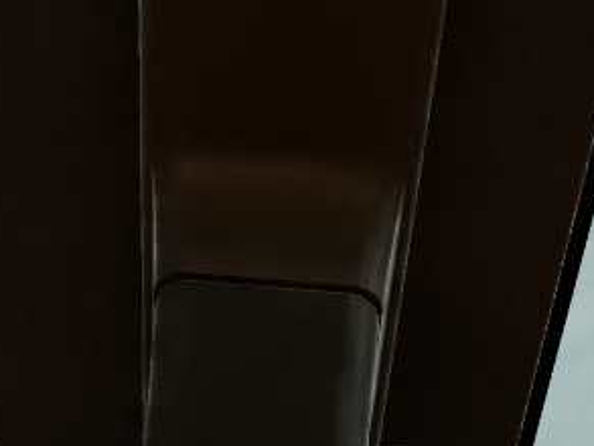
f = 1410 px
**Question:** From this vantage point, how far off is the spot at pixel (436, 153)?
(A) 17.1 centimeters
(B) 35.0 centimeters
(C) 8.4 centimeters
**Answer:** A

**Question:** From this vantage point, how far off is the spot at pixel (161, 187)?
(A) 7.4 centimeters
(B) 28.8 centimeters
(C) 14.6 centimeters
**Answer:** C

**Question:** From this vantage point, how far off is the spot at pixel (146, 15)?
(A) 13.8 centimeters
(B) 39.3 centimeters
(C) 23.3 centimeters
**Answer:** A

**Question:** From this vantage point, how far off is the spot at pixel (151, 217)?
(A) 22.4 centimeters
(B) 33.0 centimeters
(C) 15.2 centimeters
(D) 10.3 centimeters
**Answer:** C

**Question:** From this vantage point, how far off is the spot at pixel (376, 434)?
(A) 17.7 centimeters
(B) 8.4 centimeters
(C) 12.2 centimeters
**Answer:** A

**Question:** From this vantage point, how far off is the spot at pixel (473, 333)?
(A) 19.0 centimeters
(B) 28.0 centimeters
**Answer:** A

